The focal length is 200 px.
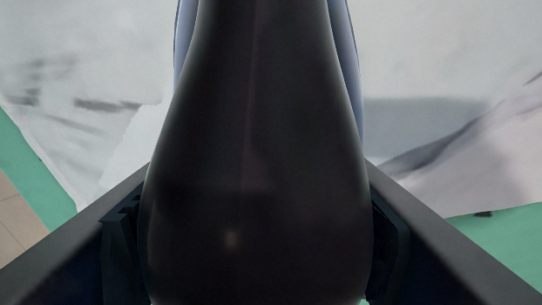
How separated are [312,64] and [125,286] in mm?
56

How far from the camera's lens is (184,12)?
6.6cm

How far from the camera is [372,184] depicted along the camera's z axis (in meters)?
0.047

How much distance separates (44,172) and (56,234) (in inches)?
10.23

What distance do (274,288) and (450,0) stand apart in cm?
22.1

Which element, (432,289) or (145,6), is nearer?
(432,289)

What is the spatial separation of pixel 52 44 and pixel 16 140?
0.369 ft

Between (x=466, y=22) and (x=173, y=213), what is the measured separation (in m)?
0.232

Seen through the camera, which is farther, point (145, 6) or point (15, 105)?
point (15, 105)

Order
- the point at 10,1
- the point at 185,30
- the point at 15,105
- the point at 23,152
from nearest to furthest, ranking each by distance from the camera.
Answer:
the point at 185,30, the point at 10,1, the point at 15,105, the point at 23,152

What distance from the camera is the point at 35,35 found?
143 mm

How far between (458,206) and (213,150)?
0.269m

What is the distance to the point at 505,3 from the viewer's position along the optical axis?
154mm

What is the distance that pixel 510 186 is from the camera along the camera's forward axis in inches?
8.19

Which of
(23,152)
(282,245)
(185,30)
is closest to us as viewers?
(282,245)

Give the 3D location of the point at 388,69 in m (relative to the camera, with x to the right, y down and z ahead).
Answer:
(0.094, -0.070, 0.167)

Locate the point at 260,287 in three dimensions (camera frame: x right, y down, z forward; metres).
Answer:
(-0.002, 0.018, 0.029)

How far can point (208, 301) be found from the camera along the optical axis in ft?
0.096

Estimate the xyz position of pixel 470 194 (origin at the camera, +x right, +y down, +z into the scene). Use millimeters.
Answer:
(189, 39, 209)

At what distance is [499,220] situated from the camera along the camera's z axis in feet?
0.768

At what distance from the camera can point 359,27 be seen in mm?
154

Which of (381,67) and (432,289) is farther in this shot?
(381,67)

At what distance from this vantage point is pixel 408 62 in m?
0.164
